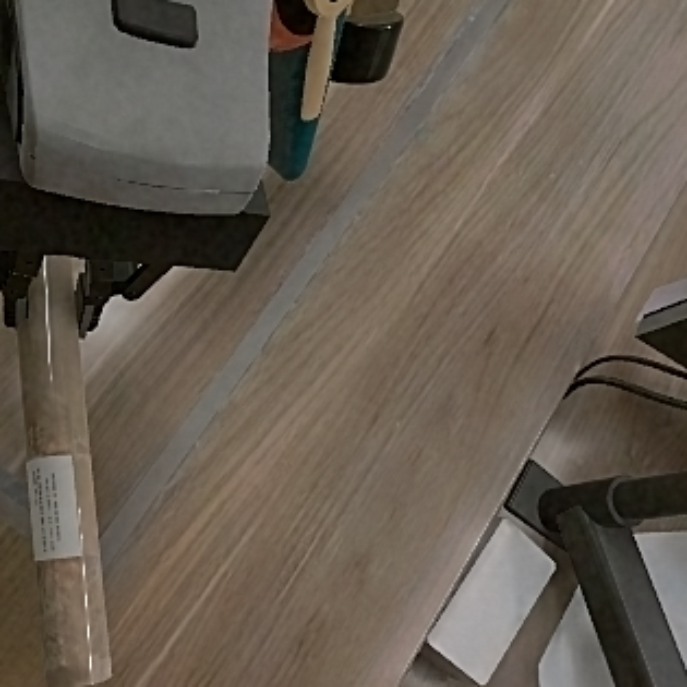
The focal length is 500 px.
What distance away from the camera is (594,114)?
73.4 centimetres

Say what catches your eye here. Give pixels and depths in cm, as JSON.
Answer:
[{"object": "white flat box", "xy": [513, 592], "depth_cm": 46.3}, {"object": "cardboard tube", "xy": [70, 496], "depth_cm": 23.2}]

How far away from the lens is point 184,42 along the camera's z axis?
0.475ft

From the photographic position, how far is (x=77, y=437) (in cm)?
25.2

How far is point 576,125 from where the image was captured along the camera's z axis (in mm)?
716

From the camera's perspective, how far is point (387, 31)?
0.46 metres

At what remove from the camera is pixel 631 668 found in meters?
0.45

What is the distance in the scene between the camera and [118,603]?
0.29 m

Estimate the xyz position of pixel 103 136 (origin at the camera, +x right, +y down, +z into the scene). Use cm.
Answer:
(-5.8, -4.7, 12.7)

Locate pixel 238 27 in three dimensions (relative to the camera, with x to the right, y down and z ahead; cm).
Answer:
(-3.3, -7.4, 15.8)

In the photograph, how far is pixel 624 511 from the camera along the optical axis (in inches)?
19.60
